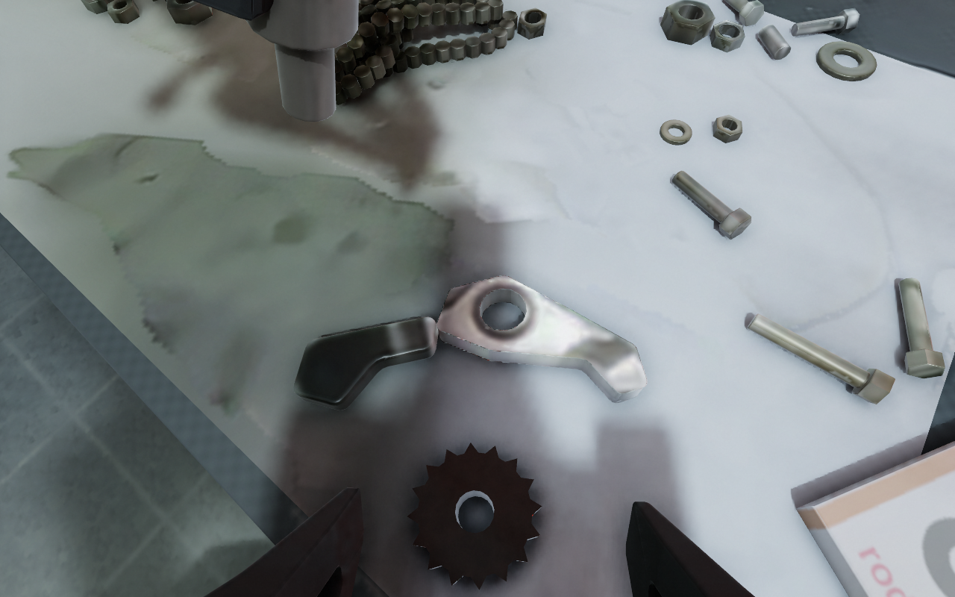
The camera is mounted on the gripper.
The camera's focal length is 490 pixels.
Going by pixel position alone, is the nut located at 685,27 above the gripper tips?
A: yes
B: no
A: yes
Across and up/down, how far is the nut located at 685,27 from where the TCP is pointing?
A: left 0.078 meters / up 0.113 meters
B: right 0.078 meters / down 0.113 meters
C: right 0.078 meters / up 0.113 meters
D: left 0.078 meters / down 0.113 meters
C: right 0.078 meters / up 0.113 meters
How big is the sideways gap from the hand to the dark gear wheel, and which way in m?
left 0.002 meters
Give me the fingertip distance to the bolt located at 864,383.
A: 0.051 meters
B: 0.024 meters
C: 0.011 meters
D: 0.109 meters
D: 0.109 meters
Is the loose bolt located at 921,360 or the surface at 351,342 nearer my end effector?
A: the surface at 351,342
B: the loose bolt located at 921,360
A: the surface at 351,342
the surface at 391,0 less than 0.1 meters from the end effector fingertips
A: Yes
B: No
B: No
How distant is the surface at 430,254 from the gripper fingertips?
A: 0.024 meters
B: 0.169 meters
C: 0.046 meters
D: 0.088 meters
D: 0.088 meters
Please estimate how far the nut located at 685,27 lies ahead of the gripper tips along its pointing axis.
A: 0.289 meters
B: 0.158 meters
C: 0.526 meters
B: 0.158 meters
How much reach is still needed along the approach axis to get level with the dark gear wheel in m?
0.015 meters
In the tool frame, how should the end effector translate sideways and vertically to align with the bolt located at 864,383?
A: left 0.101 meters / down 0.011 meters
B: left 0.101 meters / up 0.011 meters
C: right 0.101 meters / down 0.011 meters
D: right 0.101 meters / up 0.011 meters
D: right 0.101 meters / up 0.011 meters
